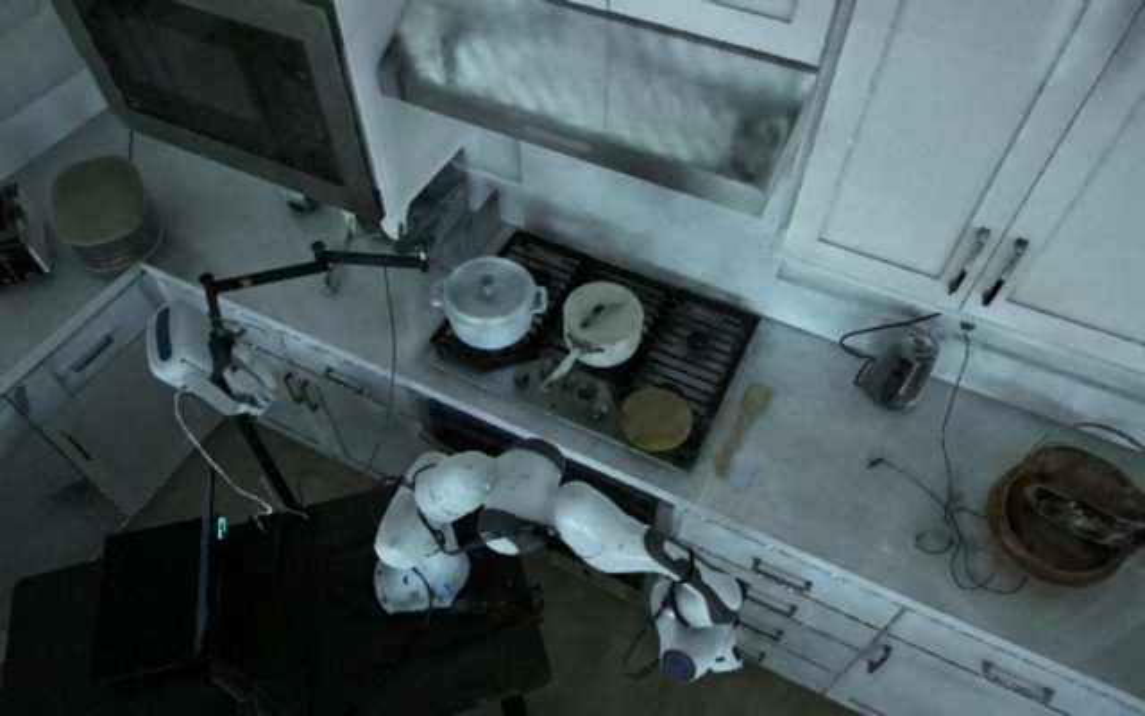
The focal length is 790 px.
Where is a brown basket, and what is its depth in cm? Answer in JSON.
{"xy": [1054, 545], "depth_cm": 177.8}
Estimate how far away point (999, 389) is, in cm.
199.6
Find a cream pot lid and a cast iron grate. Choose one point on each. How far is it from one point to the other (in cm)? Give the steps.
Cream pot lid: pixel (589, 312), depth ≈ 197.1 cm
Cast iron grate: pixel (609, 269), depth ≈ 223.1 cm
Gap in the image plane ≈ 15.0 cm
Depth gap = 223.1 - 197.1 = 26.0 cm
Total distance = √(gap in the image plane² + depth gap²) = √(15.0² + 26.0²) = 30.0 cm
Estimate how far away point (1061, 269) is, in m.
1.353
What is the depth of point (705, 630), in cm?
150.3
